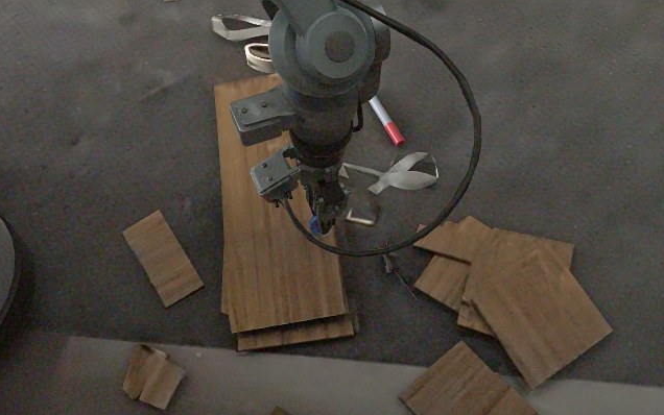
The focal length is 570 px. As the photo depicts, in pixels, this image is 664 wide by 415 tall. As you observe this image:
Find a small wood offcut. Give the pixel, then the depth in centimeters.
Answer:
(158, 388), 71.5 centimeters

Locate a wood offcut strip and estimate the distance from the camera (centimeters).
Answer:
[162,269], 81.8 centimeters

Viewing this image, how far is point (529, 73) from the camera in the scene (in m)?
1.016

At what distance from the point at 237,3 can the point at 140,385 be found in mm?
773

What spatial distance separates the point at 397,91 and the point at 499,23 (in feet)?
0.886

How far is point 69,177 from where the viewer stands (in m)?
0.920

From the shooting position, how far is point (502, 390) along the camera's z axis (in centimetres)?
70.6

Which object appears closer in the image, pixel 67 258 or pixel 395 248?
pixel 395 248

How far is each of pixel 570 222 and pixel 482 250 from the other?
15.1cm

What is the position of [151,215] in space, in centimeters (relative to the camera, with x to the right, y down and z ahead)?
(-27.6, 1.2, 87.1)

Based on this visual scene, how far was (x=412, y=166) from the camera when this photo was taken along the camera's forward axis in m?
0.910

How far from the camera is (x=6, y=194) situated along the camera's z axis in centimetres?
90.6

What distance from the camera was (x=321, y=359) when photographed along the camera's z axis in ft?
2.431

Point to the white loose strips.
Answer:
(426, 181)

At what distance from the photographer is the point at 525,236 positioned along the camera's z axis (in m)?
0.816

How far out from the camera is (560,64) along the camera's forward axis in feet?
3.367

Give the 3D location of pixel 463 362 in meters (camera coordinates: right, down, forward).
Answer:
(0.168, 0.199, 0.729)

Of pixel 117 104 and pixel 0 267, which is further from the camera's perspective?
pixel 117 104

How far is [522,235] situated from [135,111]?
678 millimetres
